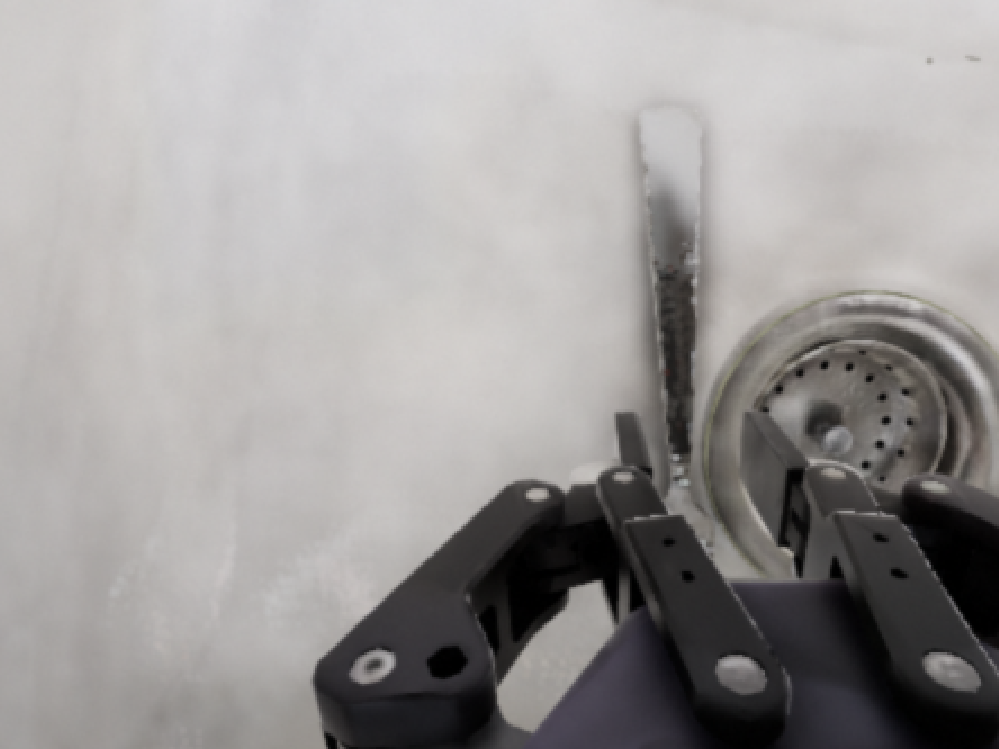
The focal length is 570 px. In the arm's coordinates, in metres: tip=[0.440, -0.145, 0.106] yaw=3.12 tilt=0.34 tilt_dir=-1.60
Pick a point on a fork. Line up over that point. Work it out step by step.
Fork: at (680, 277)
Going straight down, the gripper lands at: (679, 438)
Gap right in the image: about 0.001 m
Gap up in the image: about 0.052 m
Image right, in the arm's axes = (cos(yaw), sin(yaw)) = (cos(3.12), sin(3.12)) = (-1.000, 0.022)
Image up, in the arm's axes = (-sin(yaw), cos(yaw)) = (-0.022, -1.000)
Move = gap right * image right + gap up * image up = 0.001 * (-1.000, 0.022) + 0.052 * (-0.022, -1.000) = (-0.002, -0.052) m
Target = tip + move = (0.440, -0.145) + (-0.002, -0.052) = (0.438, -0.197) m
Distance to move = sqrt((-0.002)^2 + (-0.052)^2) = 0.052 m
Lined up already (within 0.02 m)? 0.052 >= 0.02, so no
